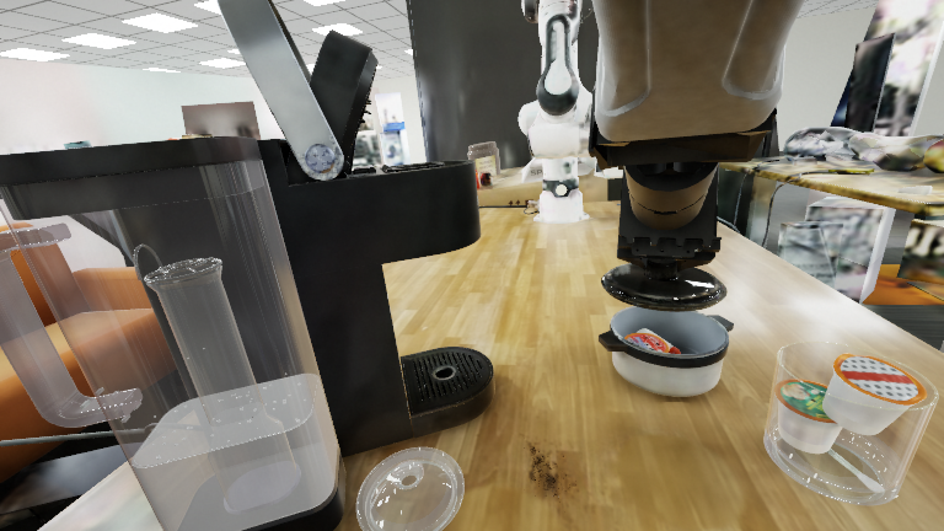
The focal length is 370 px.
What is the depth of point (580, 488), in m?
0.323
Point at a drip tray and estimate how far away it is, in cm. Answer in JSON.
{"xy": [449, 402], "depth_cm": 39.9}
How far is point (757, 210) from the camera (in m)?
1.842
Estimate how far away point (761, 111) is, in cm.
13.3
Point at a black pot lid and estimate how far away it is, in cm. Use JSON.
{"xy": [682, 298], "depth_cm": 36.2}
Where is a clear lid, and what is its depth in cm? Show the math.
Location: (423, 502)
Edges: (360, 489), (464, 489)
Size in the image = 464 - 360 = 104 px
Real size ≈ 9.2 cm
Depth = focal length · real size / size in the image = 370 · 9.2 / 104 = 32.7 cm
